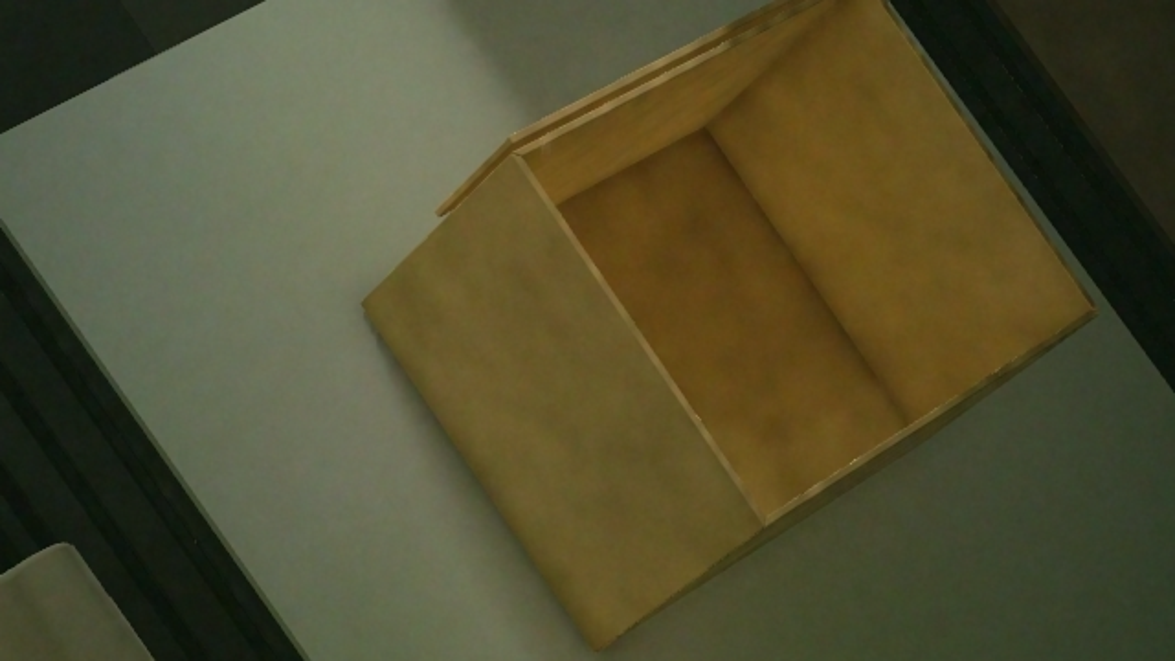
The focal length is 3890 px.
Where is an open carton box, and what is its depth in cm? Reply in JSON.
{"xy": [685, 406], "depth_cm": 170.6}
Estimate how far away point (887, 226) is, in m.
1.92
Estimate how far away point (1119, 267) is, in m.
2.10
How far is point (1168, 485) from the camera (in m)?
2.04
